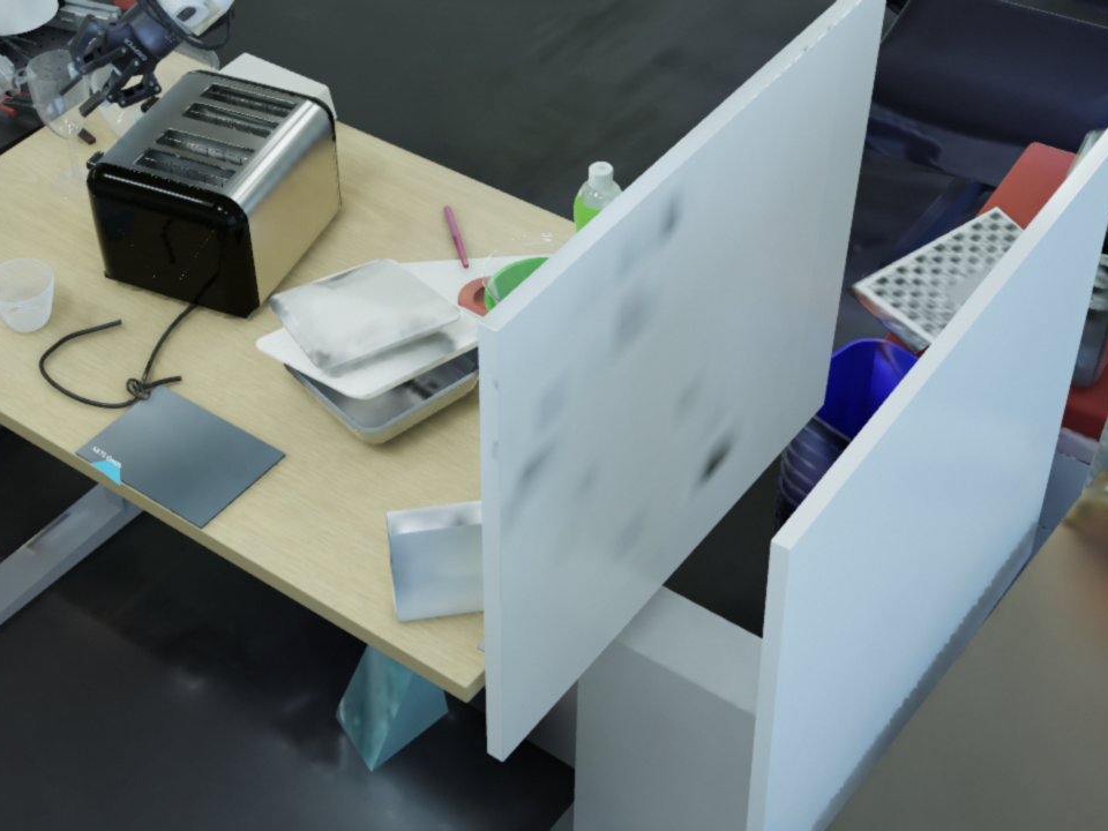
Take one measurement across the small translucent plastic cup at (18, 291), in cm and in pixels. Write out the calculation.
True span ≈ 10.0 cm
Edge pixels: (18, 258), (18, 331)
Span in the image = 331 - 258 = 73 px
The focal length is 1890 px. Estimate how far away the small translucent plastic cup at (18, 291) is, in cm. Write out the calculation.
Depth = focal length * true span / span in the image = 1890 * 10.0 / 73 = 258.9 cm
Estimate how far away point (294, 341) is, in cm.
233.1
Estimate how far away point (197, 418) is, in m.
2.37
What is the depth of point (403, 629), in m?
2.11
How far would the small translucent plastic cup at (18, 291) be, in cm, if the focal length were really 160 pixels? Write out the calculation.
Depth = focal length * true span / span in the image = 160 * 10.0 / 73 = 21.9 cm
